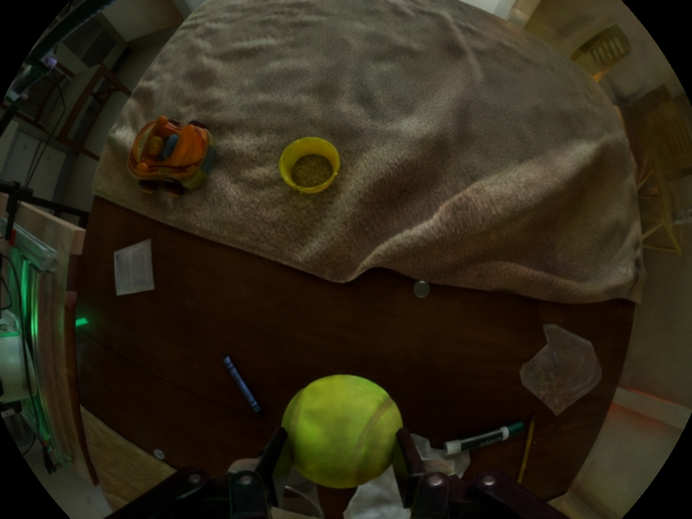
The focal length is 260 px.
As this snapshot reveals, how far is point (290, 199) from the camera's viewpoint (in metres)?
0.270

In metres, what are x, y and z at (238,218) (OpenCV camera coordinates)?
(-0.117, -0.044, 0.264)

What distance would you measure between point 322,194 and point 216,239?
0.130 m

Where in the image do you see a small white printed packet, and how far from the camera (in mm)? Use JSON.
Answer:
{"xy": [134, 257], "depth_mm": 267}

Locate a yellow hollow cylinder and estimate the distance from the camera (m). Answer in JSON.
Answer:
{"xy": [314, 146], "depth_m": 0.260}

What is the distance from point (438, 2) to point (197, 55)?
45.9 cm

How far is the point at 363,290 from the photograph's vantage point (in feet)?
0.899

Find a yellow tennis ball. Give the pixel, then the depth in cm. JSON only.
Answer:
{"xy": [355, 413], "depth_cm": 9.9}

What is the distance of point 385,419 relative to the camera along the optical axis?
0.101 metres

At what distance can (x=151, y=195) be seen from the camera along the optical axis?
266 mm

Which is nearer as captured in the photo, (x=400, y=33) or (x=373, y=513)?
(x=373, y=513)

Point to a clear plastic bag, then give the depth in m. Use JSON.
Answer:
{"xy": [559, 376], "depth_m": 0.235}

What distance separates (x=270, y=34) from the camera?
11.51 inches

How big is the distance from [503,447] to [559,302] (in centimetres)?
22.5

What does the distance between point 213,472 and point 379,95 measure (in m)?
0.564

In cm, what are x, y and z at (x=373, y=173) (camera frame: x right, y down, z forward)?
(2.8, -8.9, 25.9)

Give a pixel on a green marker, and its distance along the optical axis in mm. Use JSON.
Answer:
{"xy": [456, 448], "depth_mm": 245}

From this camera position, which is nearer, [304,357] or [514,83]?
[304,357]

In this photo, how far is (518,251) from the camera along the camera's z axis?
26.0 centimetres

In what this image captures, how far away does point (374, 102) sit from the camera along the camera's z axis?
280mm

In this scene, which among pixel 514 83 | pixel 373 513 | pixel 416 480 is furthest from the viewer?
pixel 514 83

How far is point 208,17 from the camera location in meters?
0.296
